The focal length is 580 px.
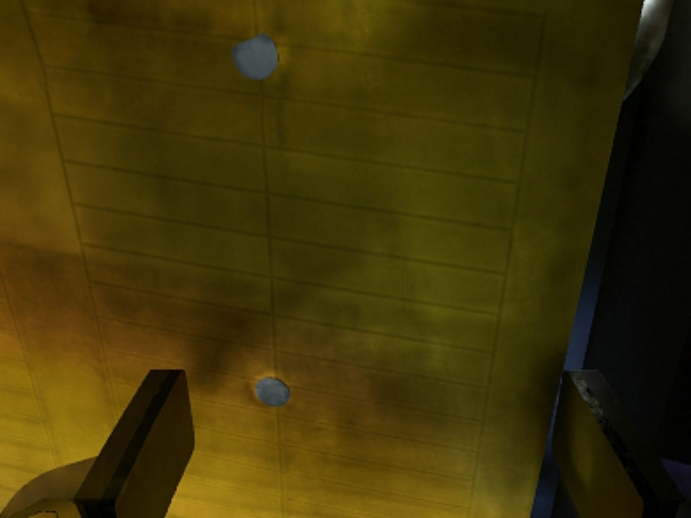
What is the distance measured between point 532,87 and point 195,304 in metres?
0.083

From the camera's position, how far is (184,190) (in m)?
0.118

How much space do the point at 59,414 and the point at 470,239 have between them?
11.8 centimetres

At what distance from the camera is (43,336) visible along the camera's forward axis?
14.3cm

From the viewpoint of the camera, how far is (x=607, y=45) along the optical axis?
0.308 ft

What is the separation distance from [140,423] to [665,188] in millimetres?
163

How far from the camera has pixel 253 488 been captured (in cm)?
15.3

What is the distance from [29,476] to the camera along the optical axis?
170mm

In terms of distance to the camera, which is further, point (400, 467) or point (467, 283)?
point (400, 467)

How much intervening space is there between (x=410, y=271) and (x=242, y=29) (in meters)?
0.055

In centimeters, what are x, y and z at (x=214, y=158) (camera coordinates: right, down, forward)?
(-2.5, -2.0, 11.3)

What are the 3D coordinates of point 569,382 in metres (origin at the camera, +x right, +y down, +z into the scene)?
(0.046, 0.025, 0.118)

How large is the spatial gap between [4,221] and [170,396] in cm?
5.6

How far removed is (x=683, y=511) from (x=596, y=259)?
158 mm

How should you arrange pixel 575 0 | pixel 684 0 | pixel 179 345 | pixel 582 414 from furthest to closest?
pixel 684 0
pixel 179 345
pixel 582 414
pixel 575 0

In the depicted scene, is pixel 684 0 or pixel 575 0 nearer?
pixel 575 0

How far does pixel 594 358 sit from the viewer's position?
23.5cm

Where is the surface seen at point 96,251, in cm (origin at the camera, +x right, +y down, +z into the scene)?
(-5.5, -0.2, 12.9)

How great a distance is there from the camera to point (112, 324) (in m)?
0.137

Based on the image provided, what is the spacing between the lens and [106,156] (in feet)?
0.386

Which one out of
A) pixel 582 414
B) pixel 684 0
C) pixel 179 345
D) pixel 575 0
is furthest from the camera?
pixel 684 0

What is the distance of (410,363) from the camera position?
0.127 m
